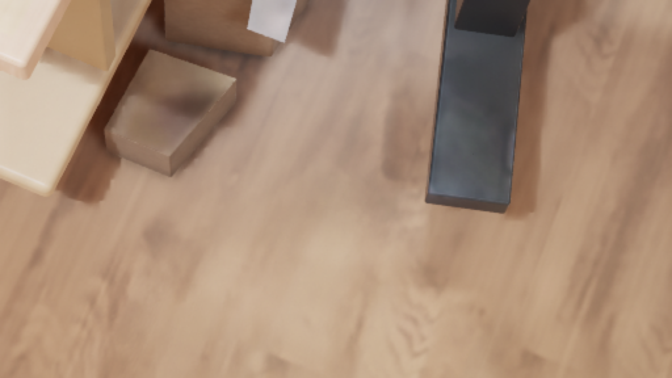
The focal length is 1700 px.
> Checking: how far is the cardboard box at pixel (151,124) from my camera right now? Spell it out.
Five feet
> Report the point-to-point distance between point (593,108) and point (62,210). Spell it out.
Two feet
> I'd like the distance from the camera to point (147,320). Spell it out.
Five feet
